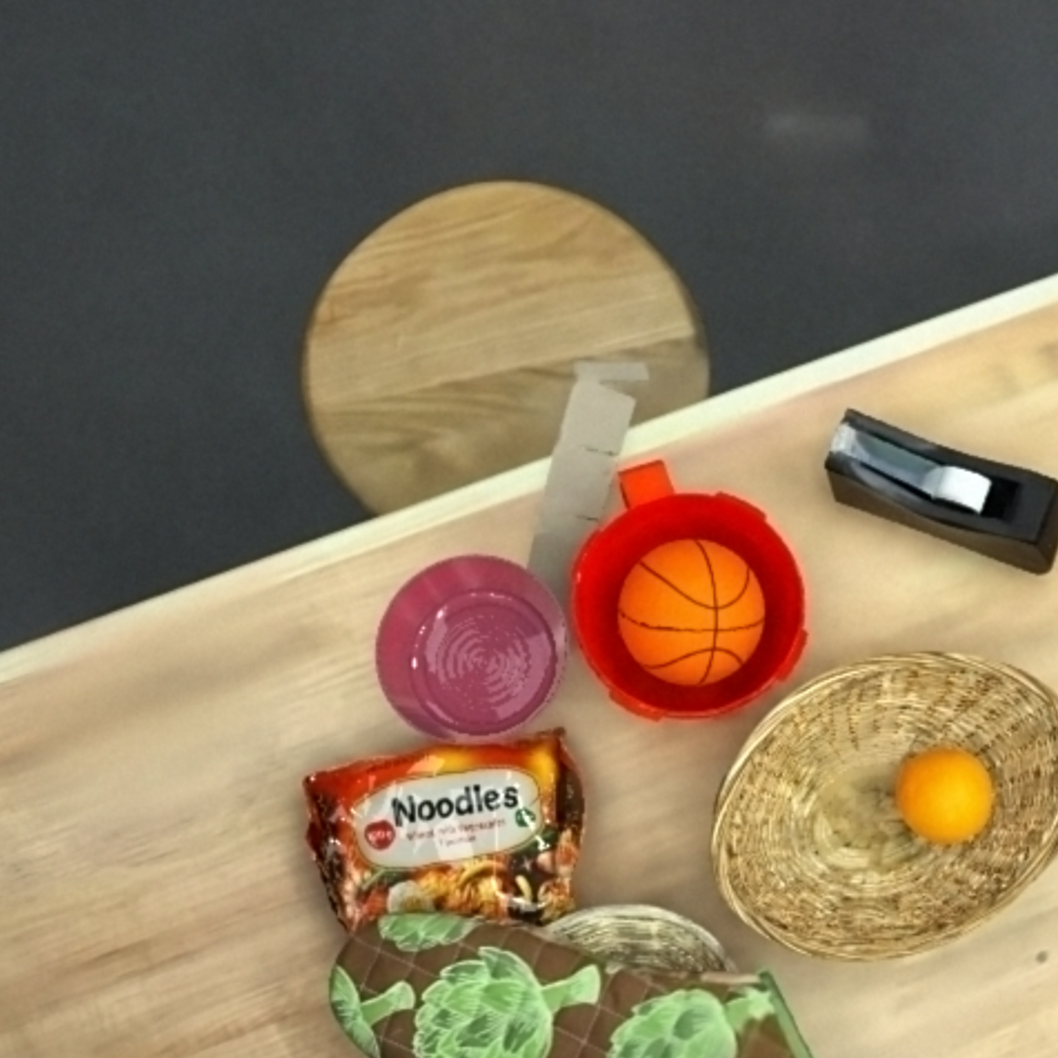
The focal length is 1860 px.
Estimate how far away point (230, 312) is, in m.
2.296
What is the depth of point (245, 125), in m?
2.358
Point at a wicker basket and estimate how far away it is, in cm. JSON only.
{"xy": [847, 794], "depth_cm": 113.5}
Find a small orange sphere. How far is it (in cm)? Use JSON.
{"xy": [927, 787], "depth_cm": 109.4}
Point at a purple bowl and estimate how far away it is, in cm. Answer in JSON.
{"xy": [496, 674], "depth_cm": 117.0}
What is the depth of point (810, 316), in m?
2.312
